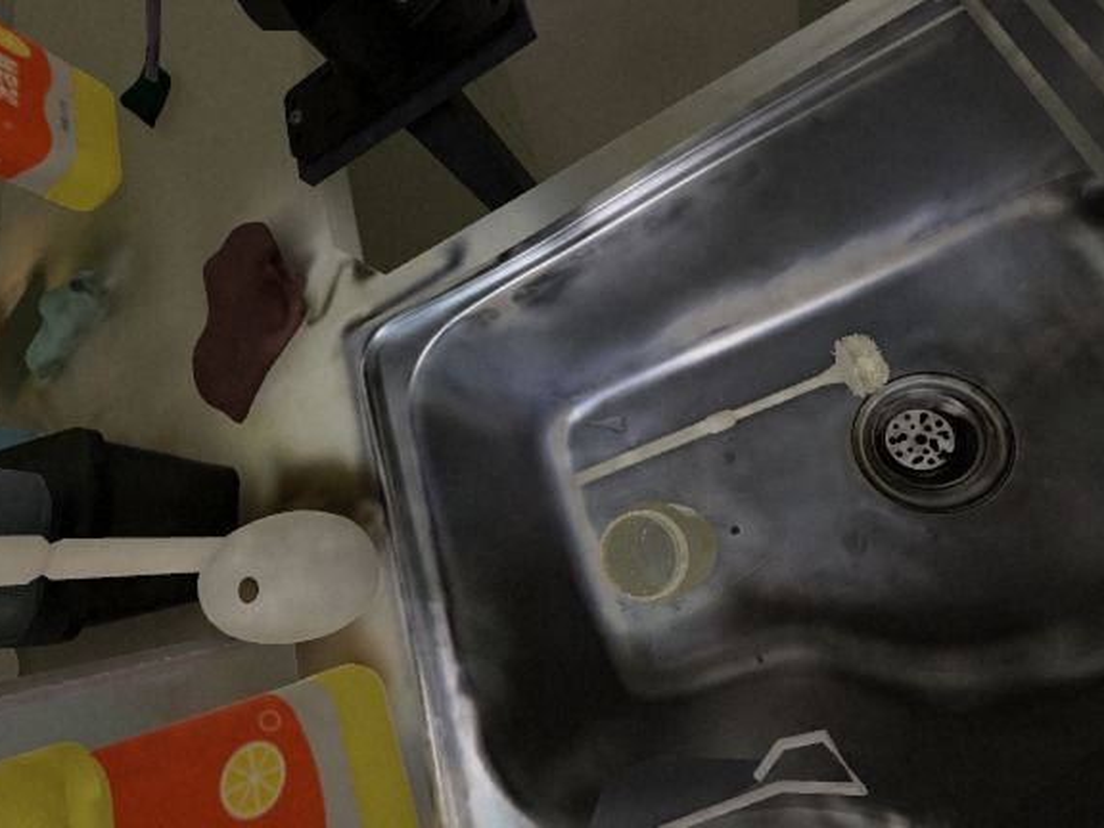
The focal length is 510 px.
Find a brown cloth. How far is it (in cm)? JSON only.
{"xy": [225, 374], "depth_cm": 38.6}
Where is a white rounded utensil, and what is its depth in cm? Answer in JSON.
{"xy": [326, 568], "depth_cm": 29.0}
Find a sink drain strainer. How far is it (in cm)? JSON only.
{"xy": [943, 478], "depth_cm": 41.6}
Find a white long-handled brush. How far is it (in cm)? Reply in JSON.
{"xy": [855, 359], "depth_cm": 38.6}
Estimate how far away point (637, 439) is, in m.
0.488
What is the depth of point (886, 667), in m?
0.373
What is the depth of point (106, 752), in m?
0.195
